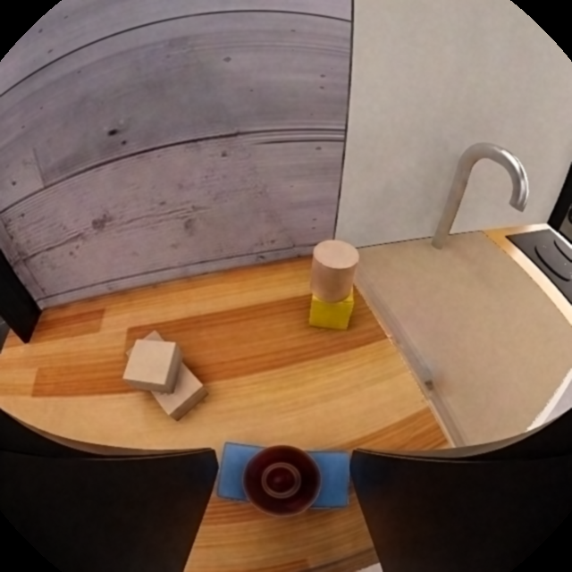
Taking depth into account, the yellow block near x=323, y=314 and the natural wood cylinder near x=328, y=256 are 4.3 cm apart.
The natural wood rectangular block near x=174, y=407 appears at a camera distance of 12.0 cm.
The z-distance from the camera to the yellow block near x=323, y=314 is 16.8 cm.
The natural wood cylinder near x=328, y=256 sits 14.5 cm from the camera.
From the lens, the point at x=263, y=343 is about 17.0 cm away.
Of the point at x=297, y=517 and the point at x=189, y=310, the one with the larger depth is the point at x=189, y=310.
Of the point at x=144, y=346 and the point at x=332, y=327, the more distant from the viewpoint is the point at x=332, y=327.
